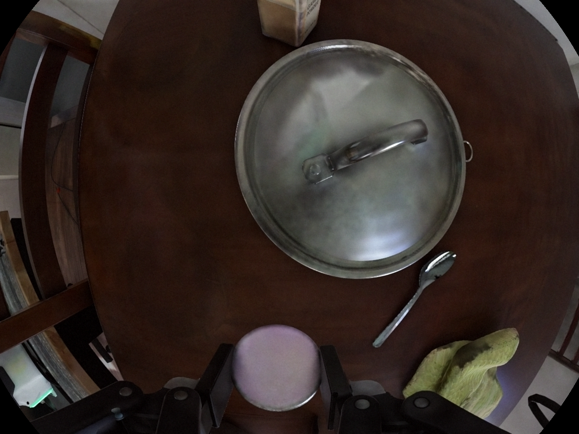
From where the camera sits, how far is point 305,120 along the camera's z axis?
0.148 meters

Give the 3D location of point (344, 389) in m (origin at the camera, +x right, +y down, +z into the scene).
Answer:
(0.019, 0.058, 0.060)

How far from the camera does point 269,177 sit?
156mm

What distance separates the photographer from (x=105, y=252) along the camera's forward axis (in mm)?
202

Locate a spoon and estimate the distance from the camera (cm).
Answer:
(428, 275), 20.2 cm

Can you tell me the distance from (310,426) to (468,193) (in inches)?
14.71

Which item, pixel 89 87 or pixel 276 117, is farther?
pixel 89 87

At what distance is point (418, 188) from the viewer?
155 mm

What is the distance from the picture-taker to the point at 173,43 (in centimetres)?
17.4

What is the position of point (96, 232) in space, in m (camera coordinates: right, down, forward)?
(-0.226, 0.018, 0.199)

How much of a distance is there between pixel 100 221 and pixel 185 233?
118 millimetres

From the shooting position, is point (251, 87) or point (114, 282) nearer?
point (251, 87)

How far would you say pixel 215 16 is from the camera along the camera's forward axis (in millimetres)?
171

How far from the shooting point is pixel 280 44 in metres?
0.177

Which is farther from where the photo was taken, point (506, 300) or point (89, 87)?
point (506, 300)

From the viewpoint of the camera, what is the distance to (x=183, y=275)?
204 mm

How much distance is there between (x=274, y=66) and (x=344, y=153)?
0.295 ft

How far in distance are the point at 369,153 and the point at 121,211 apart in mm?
237

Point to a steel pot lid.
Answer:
(382,141)
